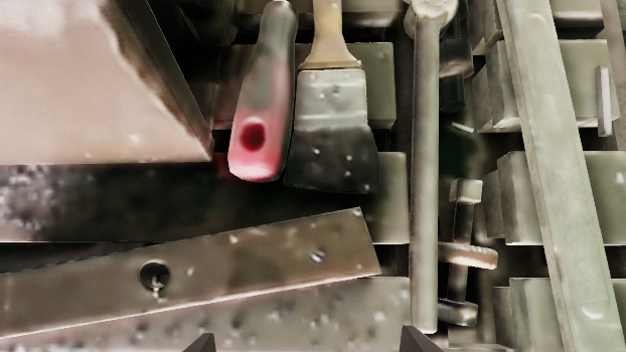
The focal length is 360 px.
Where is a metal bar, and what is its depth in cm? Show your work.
Pixel: (330, 241)
Opposite edges: (162, 243), (174, 308)
Span in the image = sqrt((174 - 162)^2 + (308 - 243)^2) = 66 px
True span ≈ 2.8 cm
Distance = focal length * true span / span in the image = 360 * 2.8 / 66 = 15.3 cm
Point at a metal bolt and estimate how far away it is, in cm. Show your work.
Pixel: (467, 310)
Opposite edges: (466, 325), (469, 179)
Span in the image = sqrt((469 - 466)^2 + (325 - 179)^2) = 146 px
True span ≈ 7.2 cm
Distance = focal length * true span / span in the image = 360 * 7.2 / 146 = 17.8 cm
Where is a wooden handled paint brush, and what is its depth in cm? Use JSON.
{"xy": [331, 107], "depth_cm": 17.2}
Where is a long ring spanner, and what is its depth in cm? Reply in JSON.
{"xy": [432, 8], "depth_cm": 18.6}
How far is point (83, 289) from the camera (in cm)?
15.4
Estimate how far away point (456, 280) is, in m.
0.177
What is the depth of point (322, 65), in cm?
18.1
